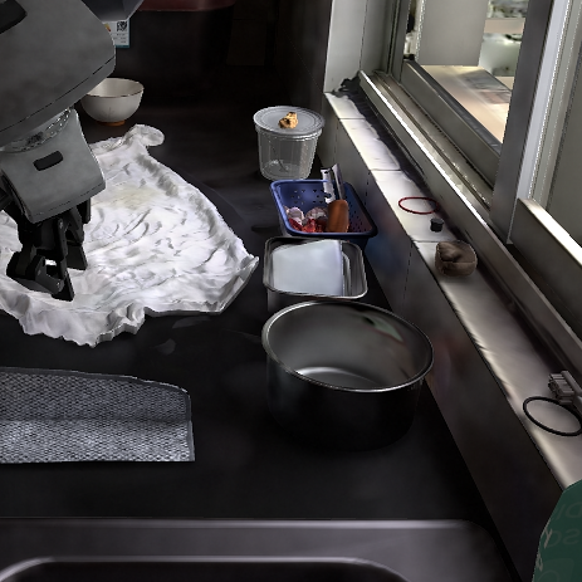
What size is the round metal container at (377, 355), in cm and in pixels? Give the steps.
Real span ≈ 12.6 cm
Opposite edges: (268, 356), (419, 394)
Apparent span = √((419 - 268)² + (394 - 356)²) = 156 px
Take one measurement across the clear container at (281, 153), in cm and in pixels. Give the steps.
Real span ≈ 7.7 cm
Opposite edges: (259, 152), (314, 156)
Apparent span = √((314 - 259)² + (156 - 152)²) = 55 px
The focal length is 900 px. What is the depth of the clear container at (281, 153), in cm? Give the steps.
Depth = focal length · real span / apparent span = 900 · 7.7 / 55 = 126.0 cm
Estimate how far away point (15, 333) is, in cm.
88.7
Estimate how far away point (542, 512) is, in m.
0.581
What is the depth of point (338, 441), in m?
0.721
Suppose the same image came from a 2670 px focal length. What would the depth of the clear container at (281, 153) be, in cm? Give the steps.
Depth = focal length · real span / apparent span = 2670 · 7.7 / 55 = 373.8 cm
